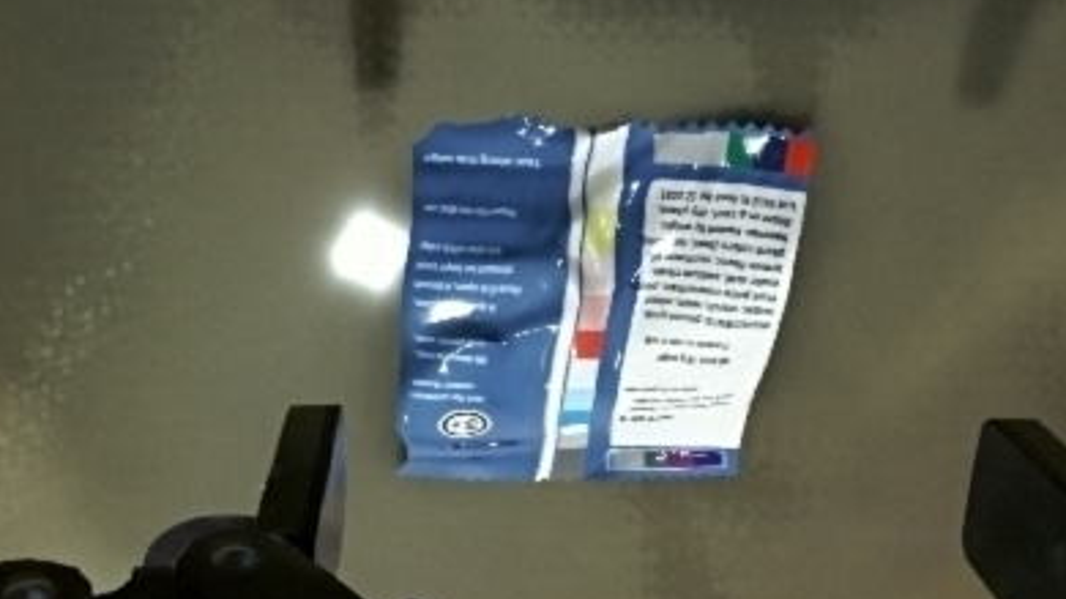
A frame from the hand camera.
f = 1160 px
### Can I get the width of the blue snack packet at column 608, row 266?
6.5 centimeters

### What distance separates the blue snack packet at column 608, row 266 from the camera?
19.9 centimeters

